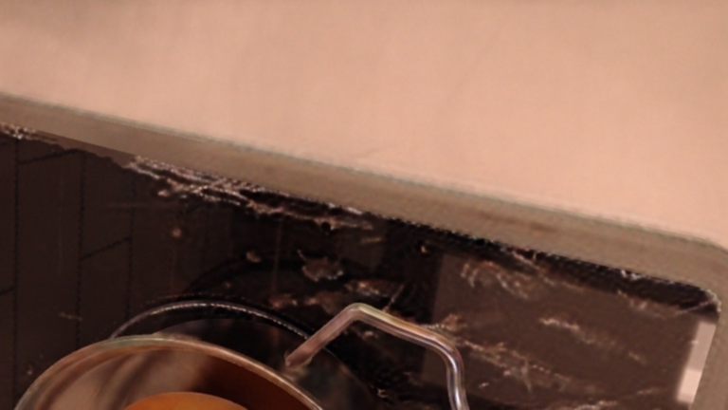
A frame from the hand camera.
Query: Camera distance of the spot at column 83, row 56? In centimeters, please.
Result: 17.0 centimetres
Query: Along the viewing direction, how far away is the spot at column 265, row 409? In centimeters, please.
Result: 16.9 centimetres
Query: Tell me: the spot at column 163, row 295 or the spot at column 413, row 196, which is nearer the camera?
Result: the spot at column 413, row 196
Query: Tell me whether the spot at column 63, row 132 is closer to the camera than the spot at column 579, row 409. Reply YES or NO.
Result: NO
Query: How far is the spot at column 265, row 409 to the spot at column 579, row 409? In centimeters, please.
Result: 7.2 centimetres
Query: please estimate depth for the spot at column 120, row 245
In centimeters, please.
Result: 17.3 centimetres
